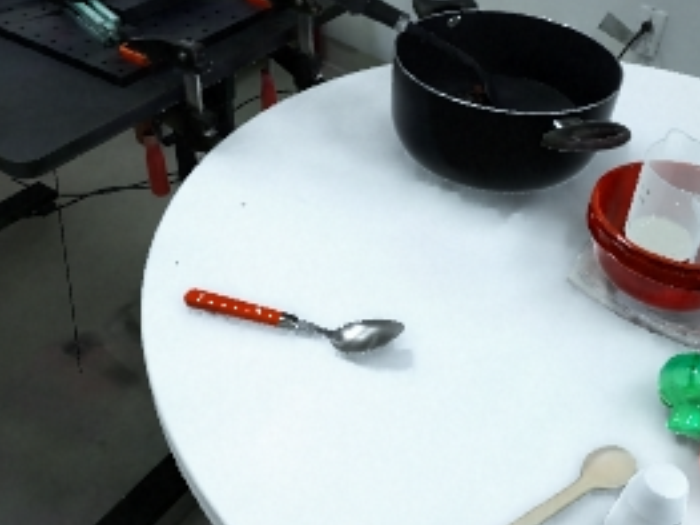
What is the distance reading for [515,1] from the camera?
81.73 inches

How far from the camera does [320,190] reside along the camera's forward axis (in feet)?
2.613

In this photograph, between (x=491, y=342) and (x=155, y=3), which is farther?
(x=155, y=3)

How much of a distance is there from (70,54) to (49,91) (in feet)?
0.205

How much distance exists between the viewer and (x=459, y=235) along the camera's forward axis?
74.6cm

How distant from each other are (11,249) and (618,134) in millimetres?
1561

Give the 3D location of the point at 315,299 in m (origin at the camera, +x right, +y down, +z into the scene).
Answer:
(-0.029, 0.034, 0.668)

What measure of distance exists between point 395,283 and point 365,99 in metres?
0.340

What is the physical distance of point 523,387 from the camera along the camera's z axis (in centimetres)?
59.7

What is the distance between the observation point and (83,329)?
65.25 inches

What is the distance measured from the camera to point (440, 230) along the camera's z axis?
0.752 m

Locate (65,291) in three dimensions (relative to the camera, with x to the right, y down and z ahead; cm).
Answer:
(-63.4, 6.9, 174.6)

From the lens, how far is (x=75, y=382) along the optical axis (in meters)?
1.542

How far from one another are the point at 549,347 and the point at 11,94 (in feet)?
1.919

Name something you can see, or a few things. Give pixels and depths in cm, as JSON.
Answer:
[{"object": "red bowl", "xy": [690, 297], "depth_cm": 62.1}, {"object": "wooden spoon", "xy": [613, 473], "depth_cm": 53.3}, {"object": "clear measuring cup", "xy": [690, 174], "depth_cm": 68.8}]

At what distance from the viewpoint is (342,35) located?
2.567m
